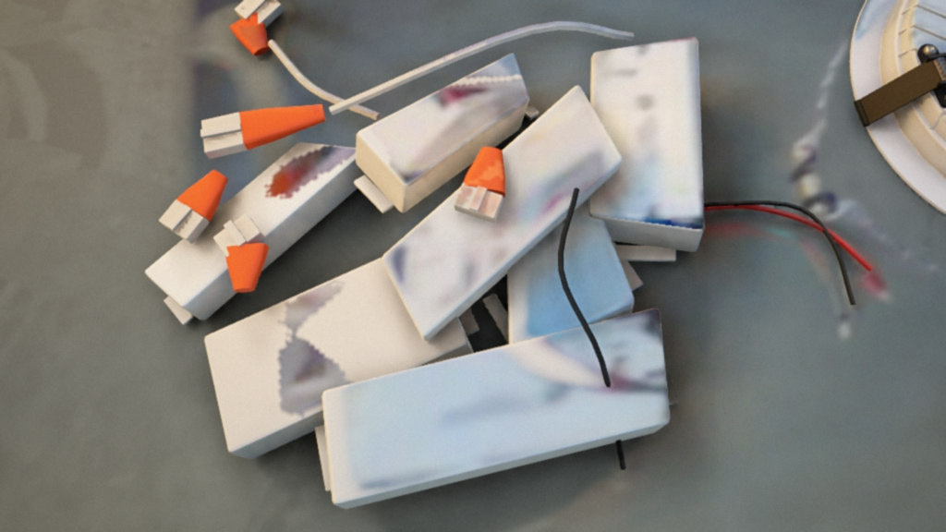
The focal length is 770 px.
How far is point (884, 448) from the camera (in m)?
0.297
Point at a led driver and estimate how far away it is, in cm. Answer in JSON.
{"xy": [661, 162], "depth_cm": 31.9}
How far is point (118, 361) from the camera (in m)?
0.349
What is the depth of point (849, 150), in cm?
34.2
